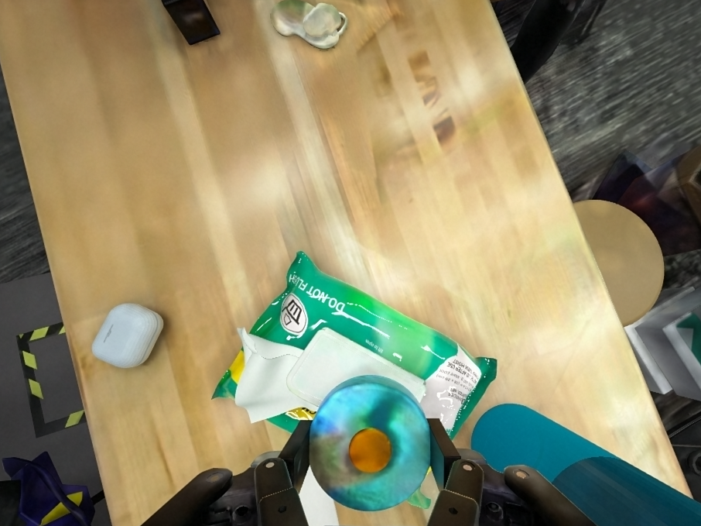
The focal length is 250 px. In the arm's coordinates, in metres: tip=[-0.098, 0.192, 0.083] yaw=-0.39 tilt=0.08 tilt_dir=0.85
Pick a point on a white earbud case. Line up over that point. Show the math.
White earbud case: at (131, 321)
Where the gripper would land: (369, 397)
Gap right in the picture ≈ -0.235 m
Gap up in the picture ≈ 0.064 m
Picture right, in the arm's axes = (cos(yaw), sin(yaw)) = (cos(-0.39), sin(-0.39)) = (0.925, -0.380)
Picture up, in the arm's axes = (-sin(yaw), cos(yaw)) = (0.380, 0.925)
Move = gap right · picture right + gap up · picture up = -0.235 · (0.925, -0.380) + 0.064 · (0.380, 0.925) = (-0.193, 0.148) m
Goal = tip + move = (-0.098, 0.192) + (-0.193, 0.148) = (-0.291, 0.340) m
Distance to move = √((-0.193)² + 0.148²) = 0.243 m
Lined up to begin with (within 0.02 m)? 0.243 ≥ 0.02, so no
